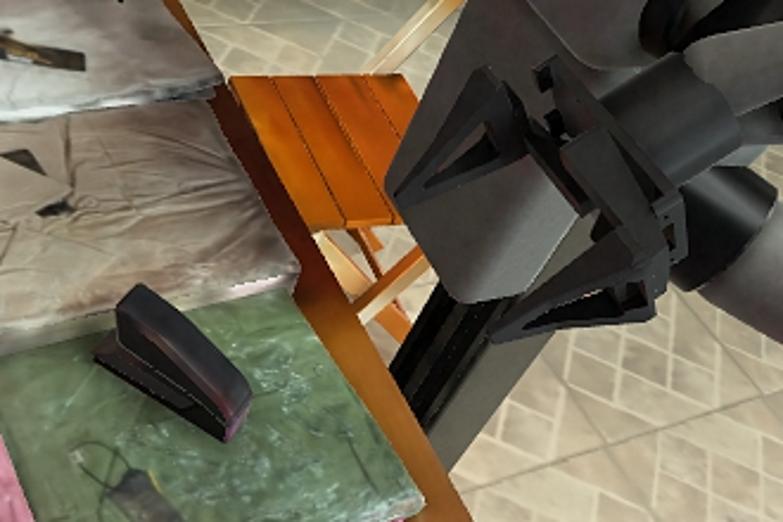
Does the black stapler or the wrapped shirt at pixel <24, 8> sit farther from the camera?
the wrapped shirt
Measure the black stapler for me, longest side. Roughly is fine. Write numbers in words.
twelve centimetres
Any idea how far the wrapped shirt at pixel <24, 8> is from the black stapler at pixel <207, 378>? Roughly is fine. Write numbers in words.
fifty-two centimetres
